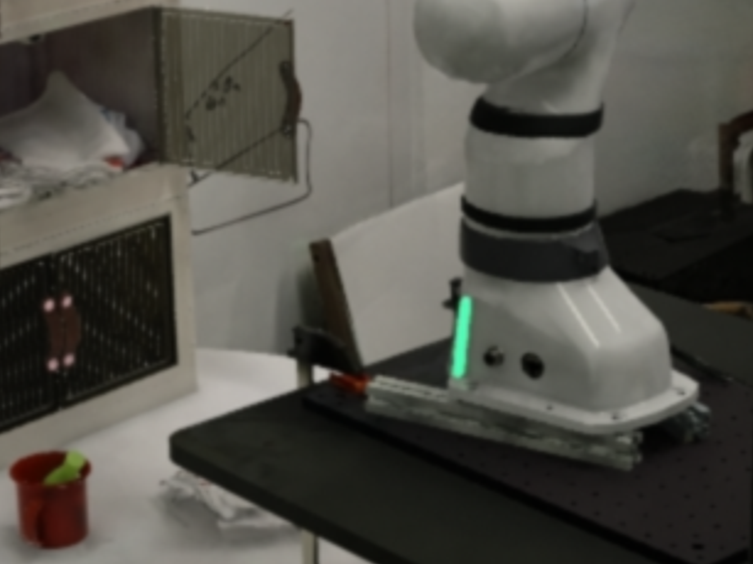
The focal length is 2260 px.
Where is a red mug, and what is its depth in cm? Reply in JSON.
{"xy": [62, 508], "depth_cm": 248.6}
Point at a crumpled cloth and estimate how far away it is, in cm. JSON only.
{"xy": [64, 131], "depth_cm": 284.2}
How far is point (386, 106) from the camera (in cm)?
351.7
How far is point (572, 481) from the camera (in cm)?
185.7
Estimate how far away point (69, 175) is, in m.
2.735
